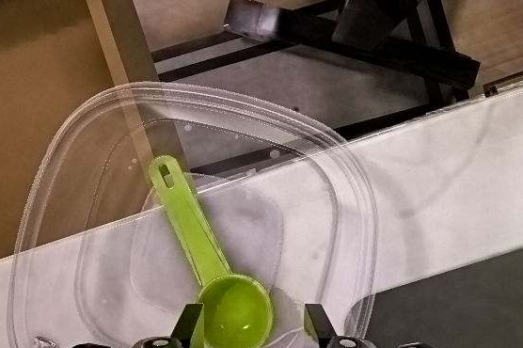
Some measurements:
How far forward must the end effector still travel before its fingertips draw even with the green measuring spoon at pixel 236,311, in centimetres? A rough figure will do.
7
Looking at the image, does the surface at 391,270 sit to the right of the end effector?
yes
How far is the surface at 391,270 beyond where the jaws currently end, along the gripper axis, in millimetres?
69
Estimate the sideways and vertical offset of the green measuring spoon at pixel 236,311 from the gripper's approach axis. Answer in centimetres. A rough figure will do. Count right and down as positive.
[-1, 2]
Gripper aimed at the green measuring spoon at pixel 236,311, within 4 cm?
yes
